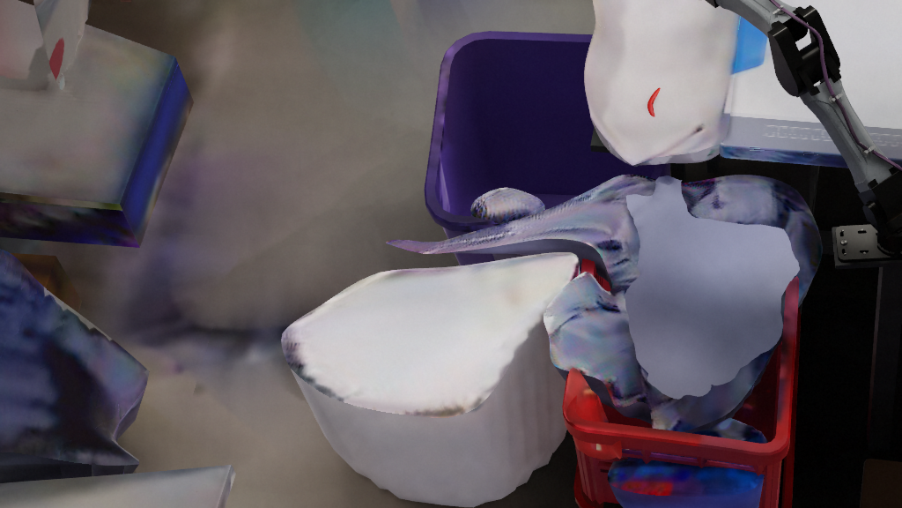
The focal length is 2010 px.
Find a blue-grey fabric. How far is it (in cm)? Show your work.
Pixel: (699, 337)
Edges: (629, 286), (785, 289)
Size in pixels = √((785 − 629)² + (289 − 286)²) = 156 px
Physical size ≈ 27.8 cm
Depth = focal length × physical size ÷ size in pixels = 2010 × 27.8 ÷ 156 = 358.2 cm
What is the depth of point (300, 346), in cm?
386.4
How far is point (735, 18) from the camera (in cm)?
379.5
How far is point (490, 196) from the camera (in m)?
3.93
